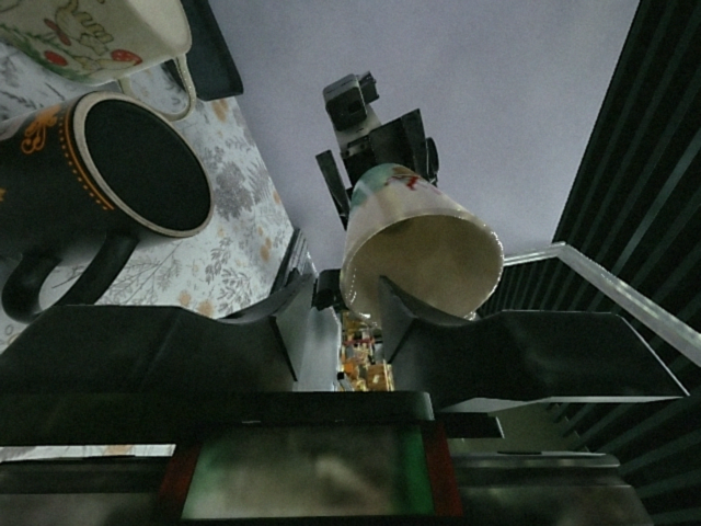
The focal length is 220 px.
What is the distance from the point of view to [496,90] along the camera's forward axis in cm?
59.0

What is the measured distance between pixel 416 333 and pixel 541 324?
47mm

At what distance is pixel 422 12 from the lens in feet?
1.652

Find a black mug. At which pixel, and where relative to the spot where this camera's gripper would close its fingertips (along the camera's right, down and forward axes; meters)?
(91,182), offset (-0.143, -0.052, -0.018)

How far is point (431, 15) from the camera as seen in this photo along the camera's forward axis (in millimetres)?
507

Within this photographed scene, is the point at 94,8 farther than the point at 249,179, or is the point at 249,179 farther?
the point at 249,179

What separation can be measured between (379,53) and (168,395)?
744 millimetres

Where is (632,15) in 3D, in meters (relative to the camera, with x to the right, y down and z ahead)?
(0.648, -0.567, 0.511)

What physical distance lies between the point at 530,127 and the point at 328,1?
0.619 m

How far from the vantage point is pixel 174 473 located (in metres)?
0.024

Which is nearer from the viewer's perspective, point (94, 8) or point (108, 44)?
point (94, 8)

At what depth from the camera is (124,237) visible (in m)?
0.151

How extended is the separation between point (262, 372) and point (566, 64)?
924 millimetres

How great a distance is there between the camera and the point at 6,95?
0.175 meters

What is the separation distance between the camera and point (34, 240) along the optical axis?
0.149 meters

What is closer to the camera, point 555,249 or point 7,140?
point 7,140

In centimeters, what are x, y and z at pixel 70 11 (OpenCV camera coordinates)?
(-21.5, -19.4, 17.1)

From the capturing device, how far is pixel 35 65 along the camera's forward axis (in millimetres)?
196
